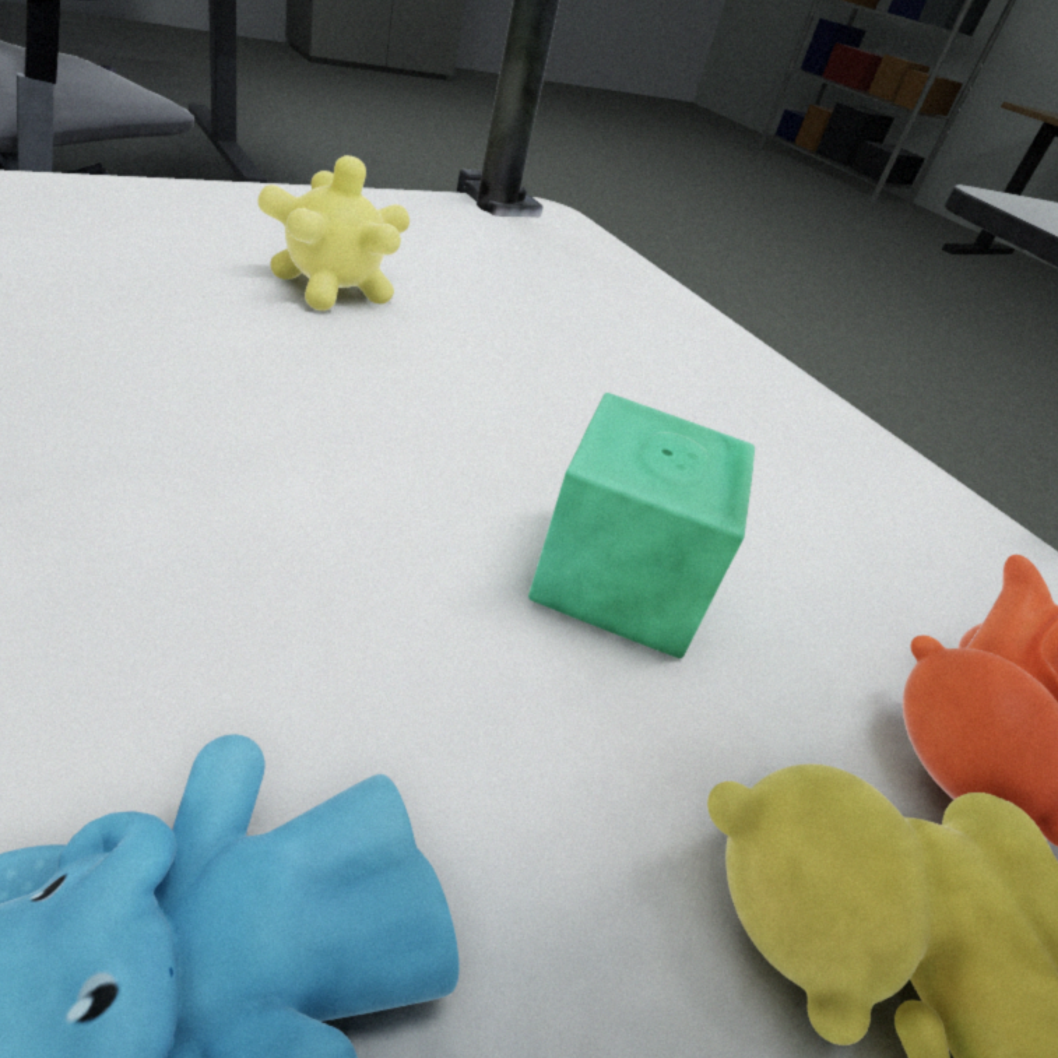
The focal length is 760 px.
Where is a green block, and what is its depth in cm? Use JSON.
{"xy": [639, 566], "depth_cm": 22.6}
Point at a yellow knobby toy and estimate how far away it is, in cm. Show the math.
Pixel: (347, 248)
Endpoints: (286, 245), (409, 221)
Span in pixels = sqrt((409 - 286)^2 + (245 - 221)^2) = 125 px
True span ≈ 6.4 cm
Depth = focal length * true span / span in pixels = 760 * 6.4 / 125 = 38.9 cm
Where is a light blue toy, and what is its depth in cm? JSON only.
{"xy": [190, 969], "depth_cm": 12.7}
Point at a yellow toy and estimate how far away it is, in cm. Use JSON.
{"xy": [965, 886], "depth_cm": 16.2}
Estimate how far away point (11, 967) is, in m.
0.113
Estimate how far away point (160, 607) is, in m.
0.212
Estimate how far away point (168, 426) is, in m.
0.276
